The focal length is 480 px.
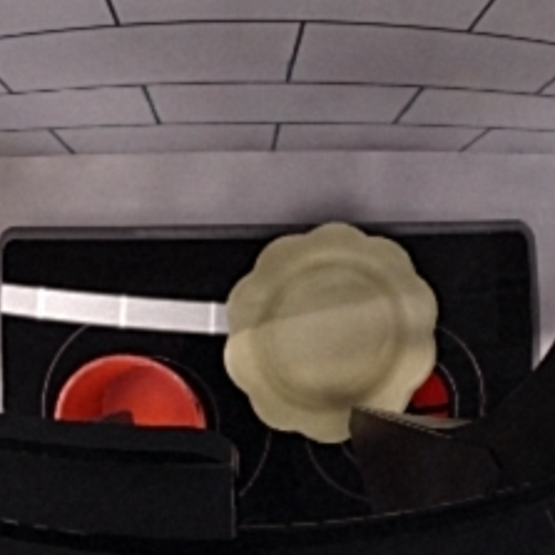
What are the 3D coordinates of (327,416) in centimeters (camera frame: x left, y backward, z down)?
(-2.2, -20.7, 6.2)

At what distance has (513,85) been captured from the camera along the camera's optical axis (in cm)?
15.3

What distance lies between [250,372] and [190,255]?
59 mm

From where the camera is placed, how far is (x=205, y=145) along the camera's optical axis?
21.4 centimetres

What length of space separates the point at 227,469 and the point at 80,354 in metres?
0.189

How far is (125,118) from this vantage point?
0.575ft

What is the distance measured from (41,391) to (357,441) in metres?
0.146

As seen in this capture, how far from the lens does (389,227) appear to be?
0.729 ft

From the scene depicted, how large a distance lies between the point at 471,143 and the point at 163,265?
0.525 ft

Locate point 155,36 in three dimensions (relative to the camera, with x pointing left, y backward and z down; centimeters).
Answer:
(3.3, -11.7, -6.6)

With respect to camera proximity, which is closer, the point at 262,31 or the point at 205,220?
the point at 262,31

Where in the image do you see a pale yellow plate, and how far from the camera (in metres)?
(344,322), 0.217 metres

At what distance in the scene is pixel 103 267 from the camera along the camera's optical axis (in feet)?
0.691

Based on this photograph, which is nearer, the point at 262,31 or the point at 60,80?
the point at 262,31

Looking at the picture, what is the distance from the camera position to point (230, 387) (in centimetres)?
21.2

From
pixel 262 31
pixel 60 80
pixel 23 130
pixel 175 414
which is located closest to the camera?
pixel 262 31

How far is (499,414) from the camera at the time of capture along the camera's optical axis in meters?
0.073

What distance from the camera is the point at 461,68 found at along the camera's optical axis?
5.54 inches
